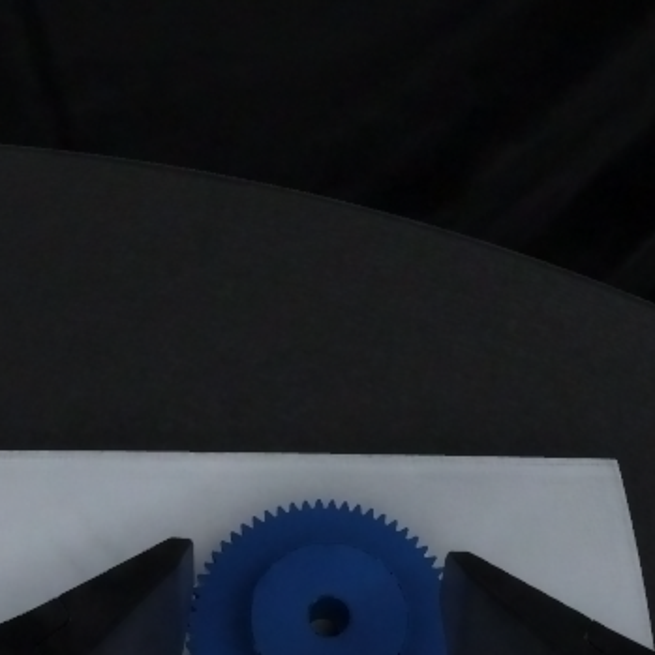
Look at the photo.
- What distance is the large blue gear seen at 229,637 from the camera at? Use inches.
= 4.8
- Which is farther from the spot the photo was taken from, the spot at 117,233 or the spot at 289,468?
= spot at 117,233
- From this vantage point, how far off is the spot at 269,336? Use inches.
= 7.8
